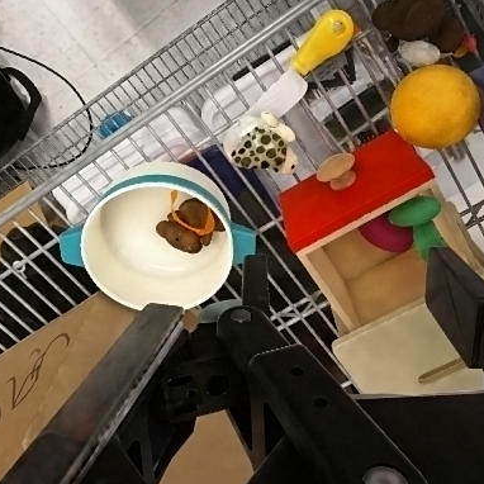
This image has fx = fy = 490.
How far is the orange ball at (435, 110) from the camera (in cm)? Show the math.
Physical span ≈ 6.3 cm
Edges: (427, 66), (443, 146)
Span in the image = √((443 − 427)² + (146 − 66)²) = 82 px
Depth = focal length × physical span / span in the image = 490 × 6.3 / 82 = 37.6 cm
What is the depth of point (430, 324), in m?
0.385
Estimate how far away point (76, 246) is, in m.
0.404
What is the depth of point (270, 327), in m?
0.113
